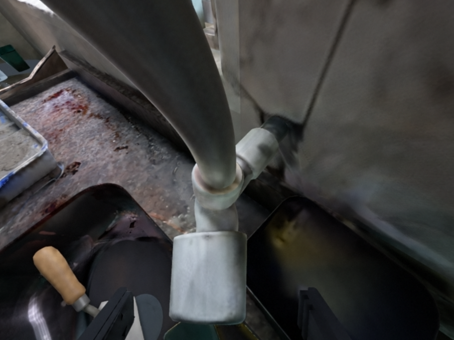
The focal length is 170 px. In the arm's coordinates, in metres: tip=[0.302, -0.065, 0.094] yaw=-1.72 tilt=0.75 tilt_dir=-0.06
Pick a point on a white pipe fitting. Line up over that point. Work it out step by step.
White pipe fitting: pixel (215, 280)
Spot straight below the gripper: (219, 304)
Offset right in the picture ≈ -0.002 m
Offset up in the picture ≈ 0.008 m
Picture right, in the arm's axes = (cos(yaw), sin(yaw)) = (cos(-1.72), sin(-1.72)) = (-0.149, -0.989)
Picture up, in the arm's axes = (-sin(yaw), cos(yaw)) = (0.989, -0.149)
Move = offset right × picture right + offset up × picture up = -0.002 × (-0.149, -0.989) + 0.008 × (0.989, -0.149) = (0.008, 0.001) m
Goal = tip + move = (0.302, -0.065) + (0.008, 0.001) = (0.310, -0.064) m
Distance to move = √(0.008² + 0.001²) = 0.008 m
Lined up before the move (within 0.02 m)? 0.008 < 0.02, so yes
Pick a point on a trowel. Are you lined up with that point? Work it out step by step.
Trowel: pixel (56, 270)
Spot straight below the gripper: (219, 304)
Offset right in the picture ≈ -0.292 m
Offset up in the picture ≈ 0.021 m
Picture right, in the arm's axes = (cos(yaw), sin(yaw)) = (cos(-1.72), sin(-1.72)) = (-0.149, -0.989)
Picture up, in the arm's axes = (-sin(yaw), cos(yaw)) = (0.989, -0.149)
Move = offset right × picture right + offset up × picture up = -0.292 × (-0.149, -0.989) + 0.021 × (0.989, -0.149) = (0.064, 0.286) m
Goal = tip + move = (0.302, -0.065) + (0.064, 0.286) = (0.366, 0.221) m
Distance to move = √(0.064² + 0.286²) = 0.293 m
Lined up (within 0.02 m)? 0.293 ≥ 0.02, so no
